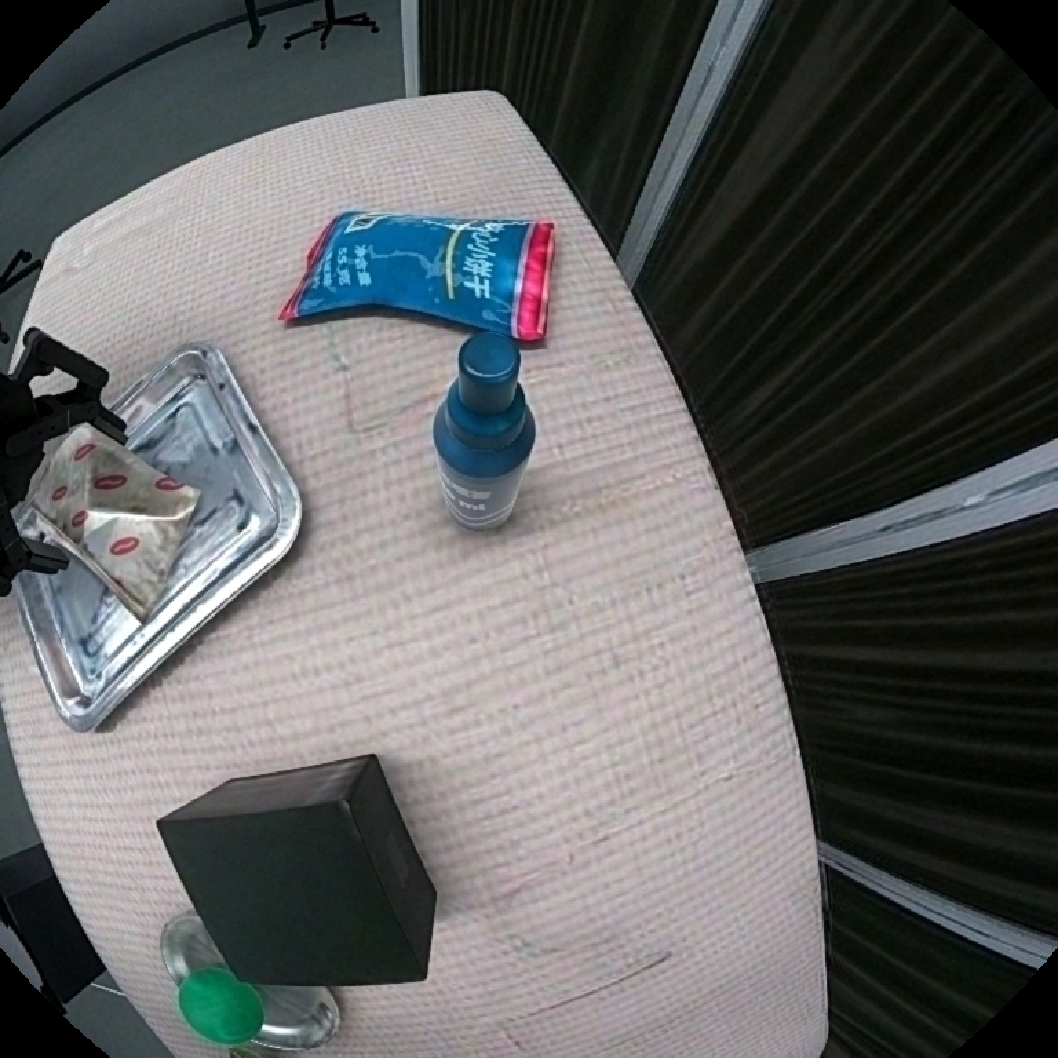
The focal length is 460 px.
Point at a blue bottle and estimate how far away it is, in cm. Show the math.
Pixel: (485, 475)
Edge pixels: (438, 463), (526, 469)
Span in pixels = √((526 - 438)² + (469 - 463)²) = 88 px
True span ≈ 3.5 cm
Depth = focal length · true span / span in pixels = 460 · 3.5 / 88 = 18.3 cm
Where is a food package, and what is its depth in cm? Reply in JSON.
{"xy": [134, 546], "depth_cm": 21.3}
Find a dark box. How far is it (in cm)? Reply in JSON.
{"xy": [334, 875], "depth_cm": 14.2}
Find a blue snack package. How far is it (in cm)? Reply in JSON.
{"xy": [397, 255], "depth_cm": 26.0}
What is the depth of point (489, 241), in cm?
28.2
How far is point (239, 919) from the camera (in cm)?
12.8
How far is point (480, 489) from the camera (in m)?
0.186
